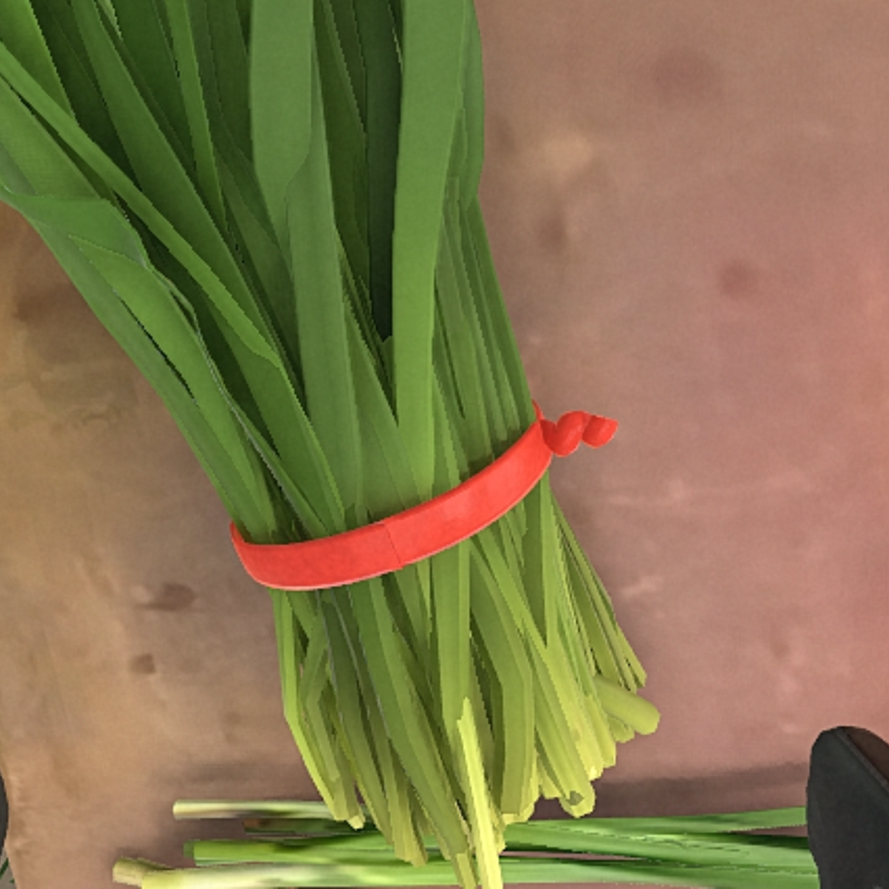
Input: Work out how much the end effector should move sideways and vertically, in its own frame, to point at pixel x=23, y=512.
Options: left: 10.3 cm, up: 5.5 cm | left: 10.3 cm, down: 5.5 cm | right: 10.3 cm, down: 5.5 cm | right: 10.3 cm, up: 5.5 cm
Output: left: 10.3 cm, down: 5.5 cm
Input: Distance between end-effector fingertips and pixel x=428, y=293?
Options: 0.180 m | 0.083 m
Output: 0.083 m
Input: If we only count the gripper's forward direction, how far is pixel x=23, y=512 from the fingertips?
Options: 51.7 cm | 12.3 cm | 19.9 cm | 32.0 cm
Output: 12.3 cm
